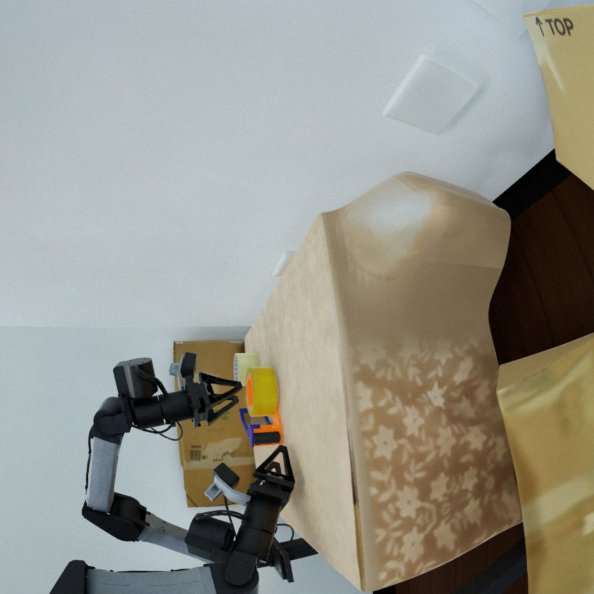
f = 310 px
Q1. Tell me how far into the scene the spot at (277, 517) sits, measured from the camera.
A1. 40.9 cm

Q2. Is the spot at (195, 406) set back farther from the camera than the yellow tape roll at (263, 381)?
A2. No

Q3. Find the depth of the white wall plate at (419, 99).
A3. 27.1 cm

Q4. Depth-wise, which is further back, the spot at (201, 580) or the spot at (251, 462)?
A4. The spot at (251, 462)

